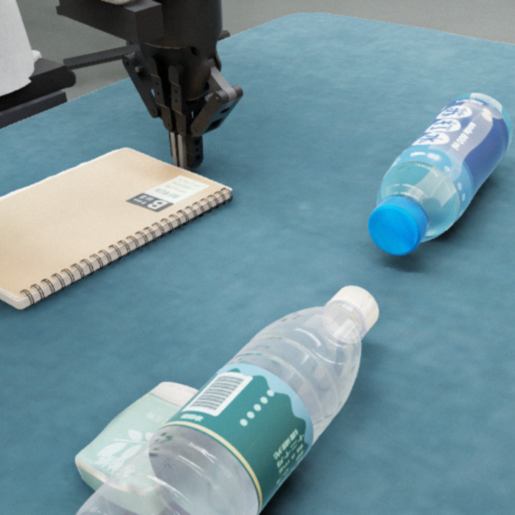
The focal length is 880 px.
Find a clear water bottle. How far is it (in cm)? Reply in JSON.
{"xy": [228, 470], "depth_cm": 40.9}
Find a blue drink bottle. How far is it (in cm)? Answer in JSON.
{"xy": [471, 156], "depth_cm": 70.1}
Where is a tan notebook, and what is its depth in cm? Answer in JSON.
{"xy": [127, 201], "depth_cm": 73.7}
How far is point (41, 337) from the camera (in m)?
0.591
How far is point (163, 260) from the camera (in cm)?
67.4
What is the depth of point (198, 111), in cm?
77.6
